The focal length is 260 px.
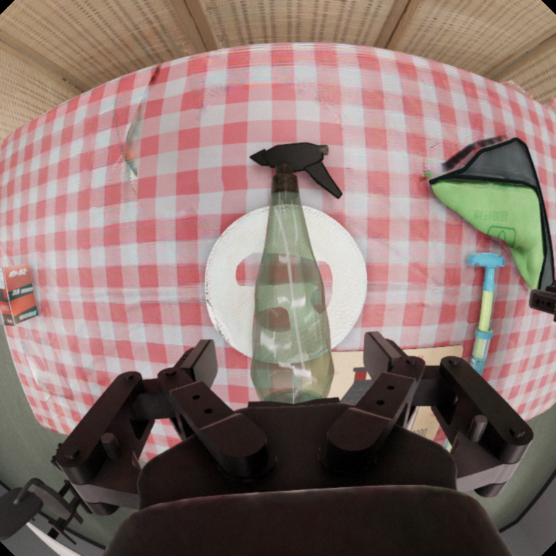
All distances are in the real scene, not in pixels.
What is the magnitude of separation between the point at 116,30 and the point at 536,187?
93.3cm

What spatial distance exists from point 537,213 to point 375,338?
1.460ft

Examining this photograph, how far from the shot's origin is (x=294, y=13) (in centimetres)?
39.7

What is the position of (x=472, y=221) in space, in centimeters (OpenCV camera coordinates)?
(27.4, -8.0, 29.6)

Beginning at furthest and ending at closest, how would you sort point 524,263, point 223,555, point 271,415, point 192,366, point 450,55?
point 450,55 → point 524,263 → point 192,366 → point 271,415 → point 223,555

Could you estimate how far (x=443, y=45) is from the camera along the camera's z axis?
1.514 feet

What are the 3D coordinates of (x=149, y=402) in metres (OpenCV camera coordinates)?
(-0.053, 0.051, 0.092)

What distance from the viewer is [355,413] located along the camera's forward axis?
60 millimetres

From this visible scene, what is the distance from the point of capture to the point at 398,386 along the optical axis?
7.3 centimetres

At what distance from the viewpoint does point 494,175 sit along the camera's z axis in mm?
283

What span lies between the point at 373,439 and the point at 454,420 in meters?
0.052

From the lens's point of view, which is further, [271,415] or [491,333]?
[491,333]

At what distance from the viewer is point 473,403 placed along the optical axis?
2.44 inches

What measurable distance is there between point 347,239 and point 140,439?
0.288 meters

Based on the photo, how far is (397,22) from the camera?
1.316 feet

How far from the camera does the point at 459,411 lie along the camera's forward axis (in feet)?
0.230

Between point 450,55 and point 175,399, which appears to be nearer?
point 175,399
